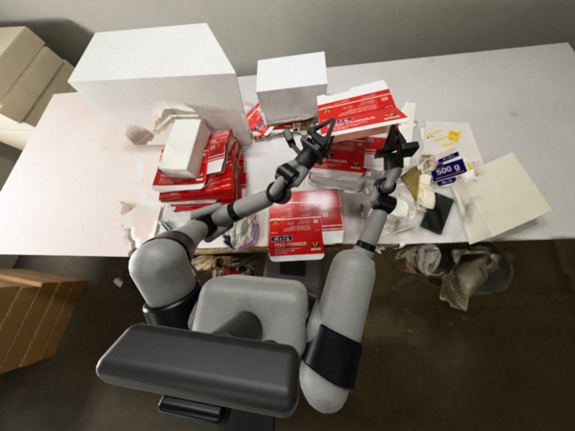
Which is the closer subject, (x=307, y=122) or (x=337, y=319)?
(x=337, y=319)

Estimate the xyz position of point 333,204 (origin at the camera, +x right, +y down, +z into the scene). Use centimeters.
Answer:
(20.8, -5.0, 75.8)

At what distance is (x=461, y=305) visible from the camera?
975 millimetres

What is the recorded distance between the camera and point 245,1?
1.10 m

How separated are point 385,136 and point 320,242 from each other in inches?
21.84

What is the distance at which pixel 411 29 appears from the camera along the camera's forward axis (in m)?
1.11

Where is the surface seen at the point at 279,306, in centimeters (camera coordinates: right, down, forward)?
(-1.2, 14.8, 27.1)

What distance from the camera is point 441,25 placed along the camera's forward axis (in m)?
1.08

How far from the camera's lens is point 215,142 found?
74.4cm

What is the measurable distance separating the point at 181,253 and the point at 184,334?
17.1 cm

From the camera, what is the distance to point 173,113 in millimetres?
771

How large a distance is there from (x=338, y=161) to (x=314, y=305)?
2.007 feet

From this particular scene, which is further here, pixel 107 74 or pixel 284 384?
pixel 107 74

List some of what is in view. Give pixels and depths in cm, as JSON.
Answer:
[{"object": "large white box", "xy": [166, 83], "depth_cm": 65.3}, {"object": "white cardboard", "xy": [497, 184], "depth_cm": 65.6}, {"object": "red carton", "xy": [300, 244], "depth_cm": 71.4}, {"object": "black phone", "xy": [441, 210], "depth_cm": 70.9}]

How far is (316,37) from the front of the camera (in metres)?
1.22

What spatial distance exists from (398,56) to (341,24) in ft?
1.63

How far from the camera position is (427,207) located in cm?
68.9

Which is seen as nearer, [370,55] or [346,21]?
[346,21]
